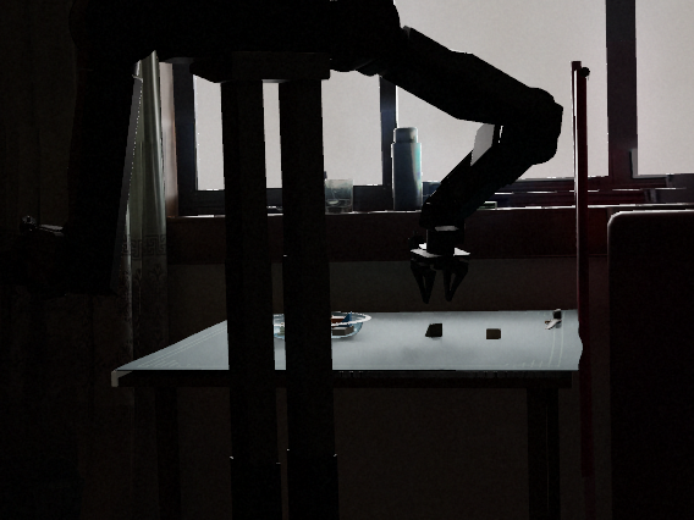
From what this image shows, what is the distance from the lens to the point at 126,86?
1.860m

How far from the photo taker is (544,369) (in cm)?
206.5

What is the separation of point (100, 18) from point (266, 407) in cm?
62.0

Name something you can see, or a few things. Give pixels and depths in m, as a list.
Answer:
- flask [402, 162]: 2.974 m

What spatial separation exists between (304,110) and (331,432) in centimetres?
48.9

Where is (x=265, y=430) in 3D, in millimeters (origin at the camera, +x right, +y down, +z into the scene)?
(-121, 253, 1863)

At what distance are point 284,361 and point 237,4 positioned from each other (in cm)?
65.8

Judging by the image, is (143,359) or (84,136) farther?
(143,359)

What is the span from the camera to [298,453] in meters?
1.928

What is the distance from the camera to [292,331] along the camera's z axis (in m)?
1.921

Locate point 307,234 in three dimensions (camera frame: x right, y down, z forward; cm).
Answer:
(-5.9, -3.7, 187.9)

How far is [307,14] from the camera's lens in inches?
76.98

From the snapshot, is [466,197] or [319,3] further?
[466,197]

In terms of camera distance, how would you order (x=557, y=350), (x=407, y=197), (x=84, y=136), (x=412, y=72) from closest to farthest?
(x=84, y=136) → (x=412, y=72) → (x=557, y=350) → (x=407, y=197)

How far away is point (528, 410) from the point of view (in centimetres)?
211.7

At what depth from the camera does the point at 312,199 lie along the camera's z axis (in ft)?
6.166

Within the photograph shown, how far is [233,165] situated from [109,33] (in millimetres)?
265

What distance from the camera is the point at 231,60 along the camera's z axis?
1803mm
